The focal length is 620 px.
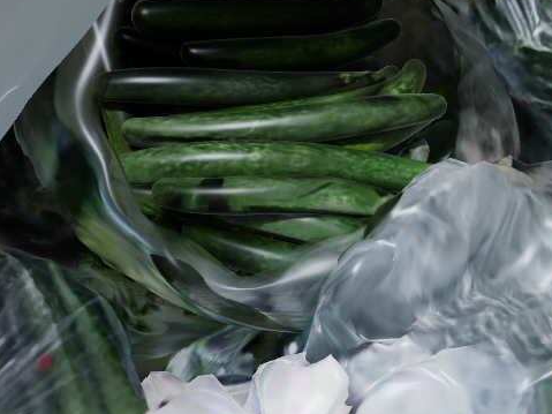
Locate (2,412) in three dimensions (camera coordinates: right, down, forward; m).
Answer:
(-0.241, 0.181, 0.547)

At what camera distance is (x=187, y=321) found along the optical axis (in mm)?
787

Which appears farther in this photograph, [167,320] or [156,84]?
[167,320]

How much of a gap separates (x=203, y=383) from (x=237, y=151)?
0.224 m

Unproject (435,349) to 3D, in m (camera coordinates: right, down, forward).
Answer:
(0.139, 0.125, 0.532)

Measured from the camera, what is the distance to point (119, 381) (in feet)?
2.017

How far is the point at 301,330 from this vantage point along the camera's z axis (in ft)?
1.952

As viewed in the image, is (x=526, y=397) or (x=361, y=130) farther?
(x=361, y=130)

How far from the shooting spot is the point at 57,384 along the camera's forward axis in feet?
1.900

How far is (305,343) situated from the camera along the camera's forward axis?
1.926 ft

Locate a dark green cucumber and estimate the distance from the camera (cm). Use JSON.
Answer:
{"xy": [347, 42], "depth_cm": 66.6}

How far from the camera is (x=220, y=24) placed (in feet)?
1.984

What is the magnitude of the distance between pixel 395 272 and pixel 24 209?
0.411m

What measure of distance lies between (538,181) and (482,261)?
0.103m

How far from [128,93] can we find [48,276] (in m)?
0.204

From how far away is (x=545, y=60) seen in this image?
879mm

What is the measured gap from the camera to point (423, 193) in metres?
0.539

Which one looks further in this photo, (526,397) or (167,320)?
(167,320)
